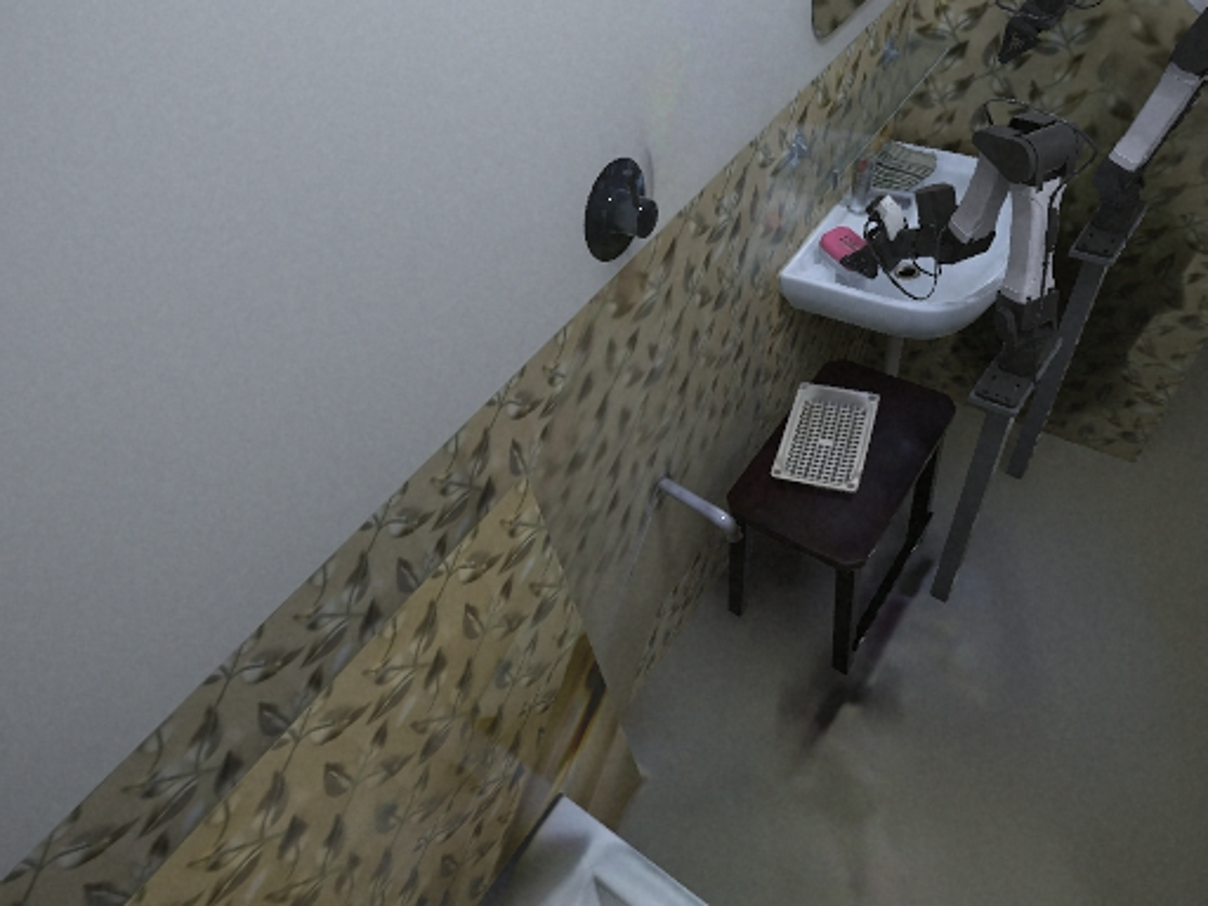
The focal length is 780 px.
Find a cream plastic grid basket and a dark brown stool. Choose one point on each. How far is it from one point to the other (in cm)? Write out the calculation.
Cream plastic grid basket: at (815, 428), depth ≈ 172.3 cm
Dark brown stool: at (923, 428), depth ≈ 168.6 cm
Offset in the image plane ≈ 22.3 cm
Depth offset = 172.3 - 168.6 = 3.7 cm
Total distance = √(offset in the image plane² + depth offset²) = √(22.3² + 3.7²) = 22.6 cm
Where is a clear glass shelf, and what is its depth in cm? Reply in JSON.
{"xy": [859, 130], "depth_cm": 150.3}
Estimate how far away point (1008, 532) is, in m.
2.05
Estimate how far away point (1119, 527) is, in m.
2.01
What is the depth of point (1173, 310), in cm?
177.9
